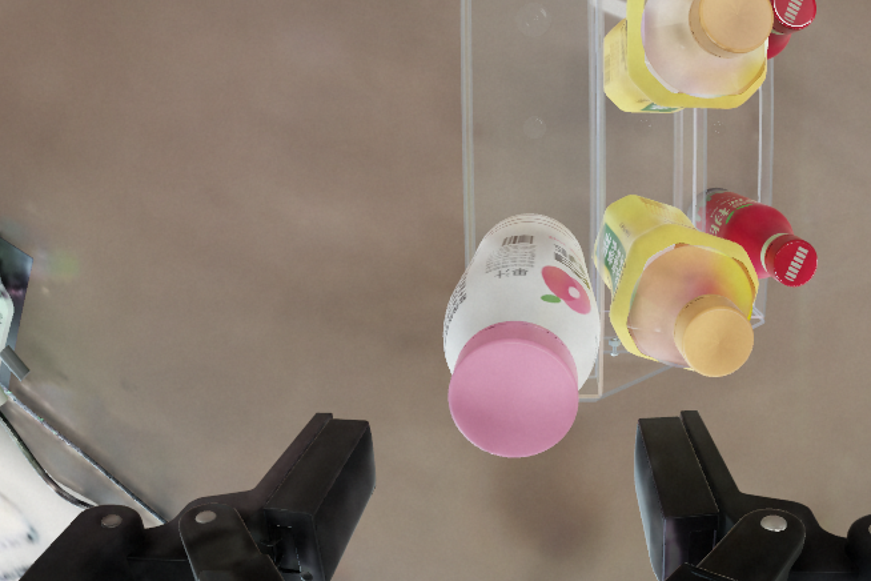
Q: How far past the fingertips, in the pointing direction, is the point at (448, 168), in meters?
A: 0.372
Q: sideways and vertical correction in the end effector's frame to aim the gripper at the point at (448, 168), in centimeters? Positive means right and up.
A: [-7.1, 4.8]
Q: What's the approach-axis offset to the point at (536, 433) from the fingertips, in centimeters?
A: 1.8
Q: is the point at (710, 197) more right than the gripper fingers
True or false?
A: true
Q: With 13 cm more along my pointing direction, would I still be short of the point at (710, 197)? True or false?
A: true
